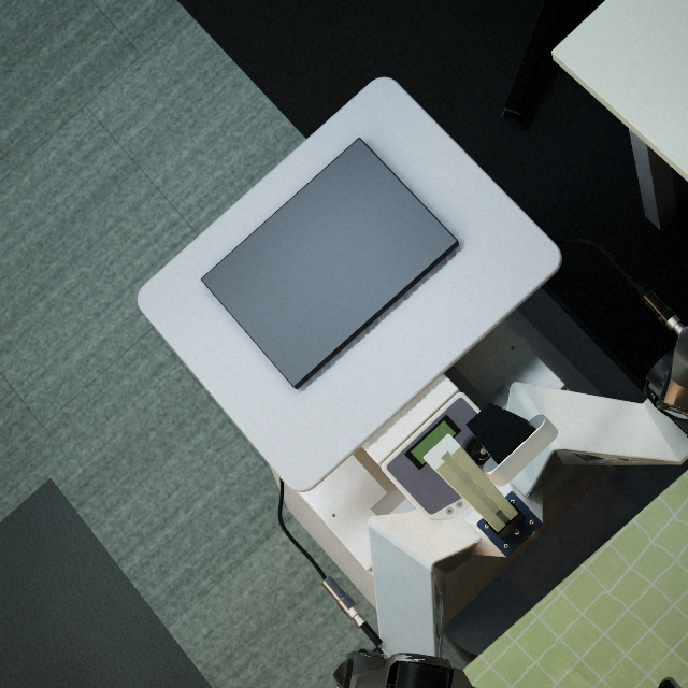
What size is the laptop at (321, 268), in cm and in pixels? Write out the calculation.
Real span ≈ 31.9 cm
Edges: (248, 334), (410, 190)
Span in pixels = √((410 − 248)² + (334 − 190)²) = 217 px
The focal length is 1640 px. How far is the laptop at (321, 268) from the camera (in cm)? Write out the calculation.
Depth = focal length × real span / span in pixels = 1640 × 31.9 / 217 = 241.1 cm
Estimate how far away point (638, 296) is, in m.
3.131
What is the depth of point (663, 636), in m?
2.236
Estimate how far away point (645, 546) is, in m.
2.273
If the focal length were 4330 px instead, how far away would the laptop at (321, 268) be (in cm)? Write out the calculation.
Depth = focal length × real span / span in pixels = 4330 × 31.9 / 217 = 636.5 cm
